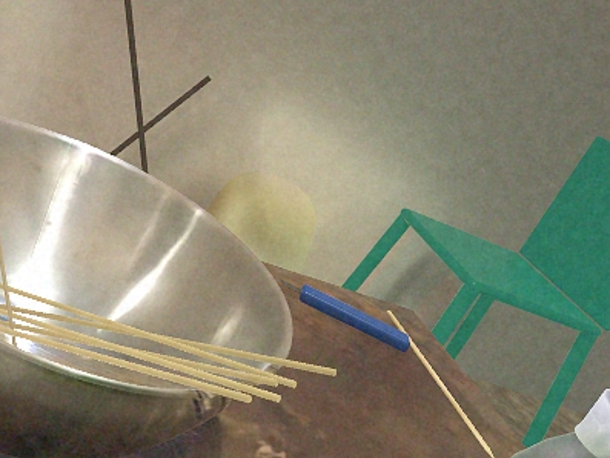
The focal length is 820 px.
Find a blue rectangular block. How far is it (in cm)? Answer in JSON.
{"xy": [340, 309], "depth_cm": 73.5}
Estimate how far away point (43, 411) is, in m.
0.325
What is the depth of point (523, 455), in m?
0.296
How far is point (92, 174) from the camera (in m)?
0.519
